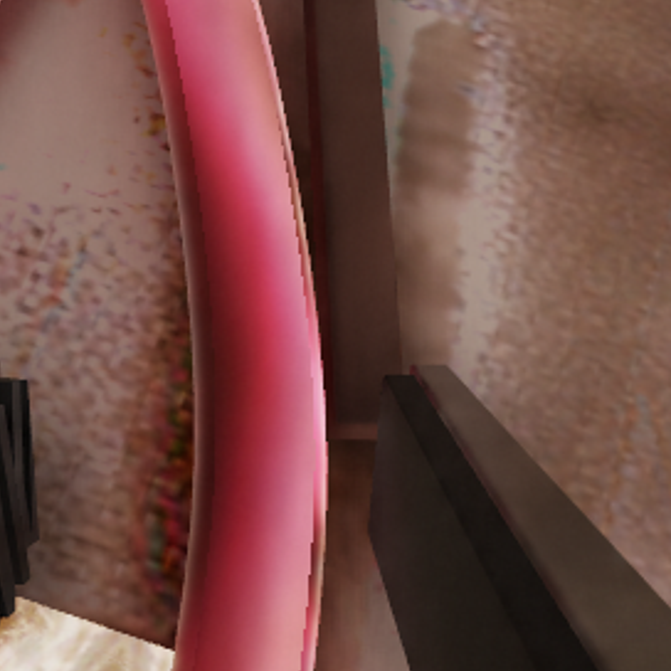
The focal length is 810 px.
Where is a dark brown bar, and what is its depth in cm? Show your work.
Pixel: (344, 97)
Edge pixels: (311, 161), (386, 155)
Size in the image = √((386 − 311)² + (161 − 155)²) = 75 px
True size ≈ 1.0 cm
Depth = focal length × true size / size in the image = 810 × 1.0 / 75 = 10.8 cm
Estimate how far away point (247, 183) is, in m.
0.097
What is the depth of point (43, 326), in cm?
10.9
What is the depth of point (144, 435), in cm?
10.7
